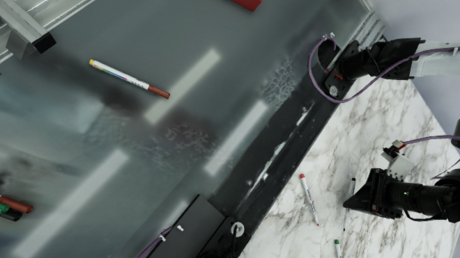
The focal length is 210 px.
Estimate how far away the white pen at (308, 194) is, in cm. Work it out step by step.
Actual size: about 13.5 cm
Endpoints: (301, 173), (318, 224)
Apparent size = sqrt((318 - 301)^2 + (224 - 173)^2) = 54 px
Depth = focal length * actual size / apparent size = 210 * 13.5 / 54 = 52.5 cm
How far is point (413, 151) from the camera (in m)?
0.710
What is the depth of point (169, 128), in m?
0.410
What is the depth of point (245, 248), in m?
0.452
